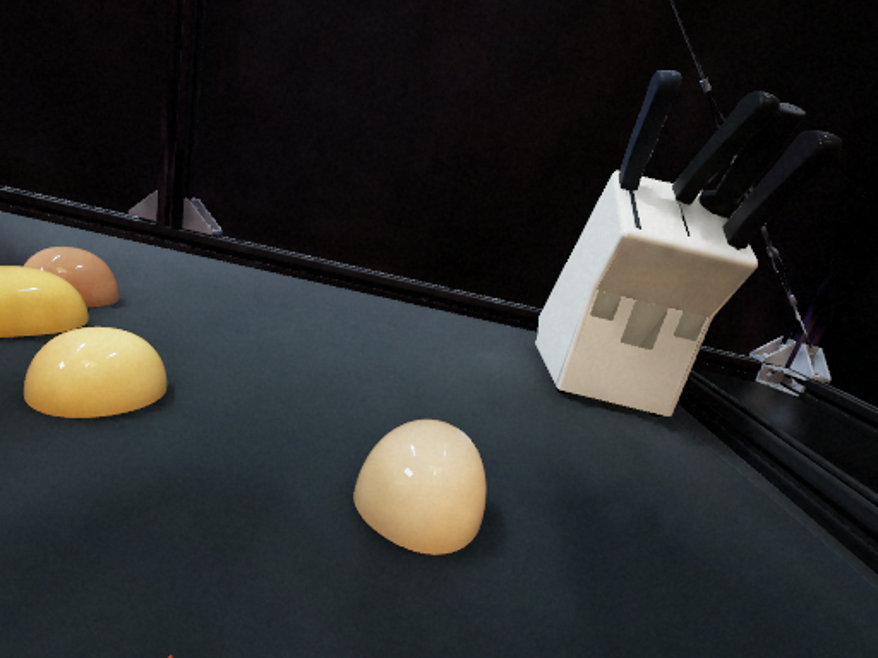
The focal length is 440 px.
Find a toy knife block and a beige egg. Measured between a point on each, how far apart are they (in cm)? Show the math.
Toy knife block: pixel (674, 275), depth: about 22.7 cm
Beige egg: pixel (422, 475), depth: about 12.4 cm
Difference across the image: about 14.5 cm
Depth difference = 22.7 - 12.4 = 10.3 cm
Distance = sqrt(difference across the image^2 + depth difference^2) = sqrt(14.5^2 + 10.3^2) = 17.8 cm
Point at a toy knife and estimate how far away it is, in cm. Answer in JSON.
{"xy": [649, 120], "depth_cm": 21.4}
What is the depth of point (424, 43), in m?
0.36
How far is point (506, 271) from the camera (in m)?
0.42
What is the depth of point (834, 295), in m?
0.40
